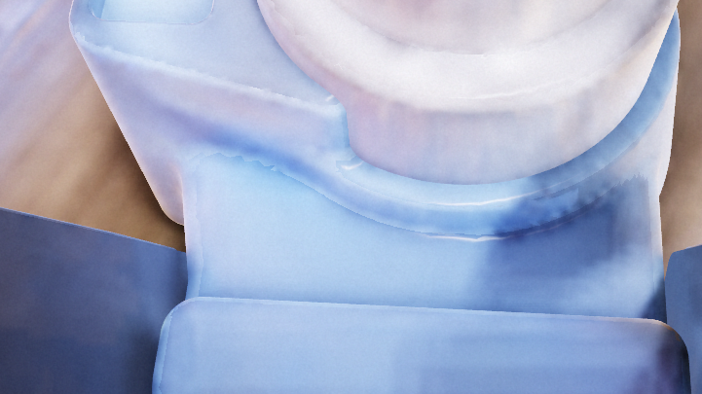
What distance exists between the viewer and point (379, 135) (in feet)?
0.249

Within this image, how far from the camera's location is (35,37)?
125mm

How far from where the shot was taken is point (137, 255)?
75 mm

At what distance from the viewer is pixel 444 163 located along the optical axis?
77mm

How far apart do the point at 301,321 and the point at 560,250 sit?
2.4 cm

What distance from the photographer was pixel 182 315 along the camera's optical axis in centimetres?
7.2

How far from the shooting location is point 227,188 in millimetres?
85

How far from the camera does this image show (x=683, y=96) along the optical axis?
0.379 ft

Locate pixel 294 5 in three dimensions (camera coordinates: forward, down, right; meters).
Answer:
(0.074, -0.014, -0.004)

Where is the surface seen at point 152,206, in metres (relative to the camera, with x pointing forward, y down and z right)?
(0.112, 0.001, -0.023)

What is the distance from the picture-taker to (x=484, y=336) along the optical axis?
0.228ft

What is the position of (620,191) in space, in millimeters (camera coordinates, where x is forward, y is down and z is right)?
(83, -1, 24)

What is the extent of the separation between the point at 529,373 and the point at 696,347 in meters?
0.020

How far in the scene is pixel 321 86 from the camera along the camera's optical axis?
75mm

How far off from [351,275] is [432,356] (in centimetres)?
1.4
